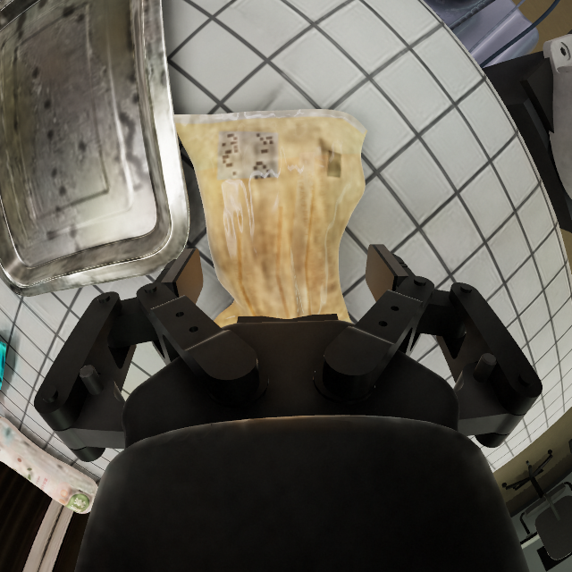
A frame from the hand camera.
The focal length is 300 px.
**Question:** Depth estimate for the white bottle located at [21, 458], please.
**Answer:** About 23.3 cm

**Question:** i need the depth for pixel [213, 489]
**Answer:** About 2.2 cm

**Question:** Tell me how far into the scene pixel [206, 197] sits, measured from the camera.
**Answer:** About 14.4 cm

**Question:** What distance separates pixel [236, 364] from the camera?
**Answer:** About 6.0 cm

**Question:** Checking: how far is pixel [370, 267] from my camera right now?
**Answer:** About 14.3 cm

